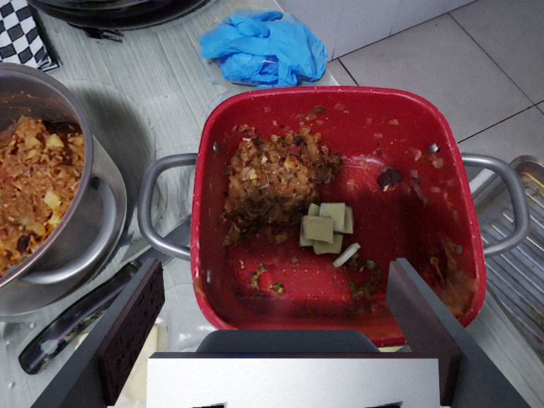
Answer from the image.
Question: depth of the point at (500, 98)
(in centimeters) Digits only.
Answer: 166.8

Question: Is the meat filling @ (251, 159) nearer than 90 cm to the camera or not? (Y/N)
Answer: Y

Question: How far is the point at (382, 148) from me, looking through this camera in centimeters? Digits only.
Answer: 43.2

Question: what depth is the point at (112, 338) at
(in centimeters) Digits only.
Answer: 10.5

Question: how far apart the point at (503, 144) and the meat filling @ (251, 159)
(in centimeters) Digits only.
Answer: 156.0

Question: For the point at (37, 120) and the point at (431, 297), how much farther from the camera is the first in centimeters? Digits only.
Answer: 27.6

